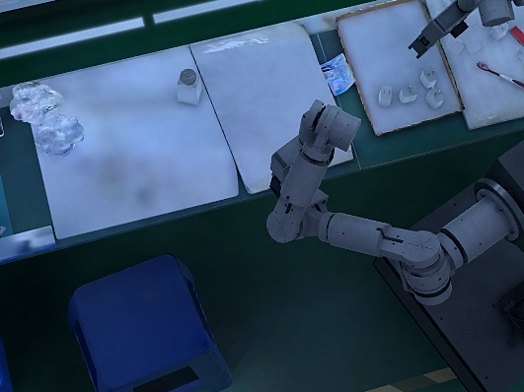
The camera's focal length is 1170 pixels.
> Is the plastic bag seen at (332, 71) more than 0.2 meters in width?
No
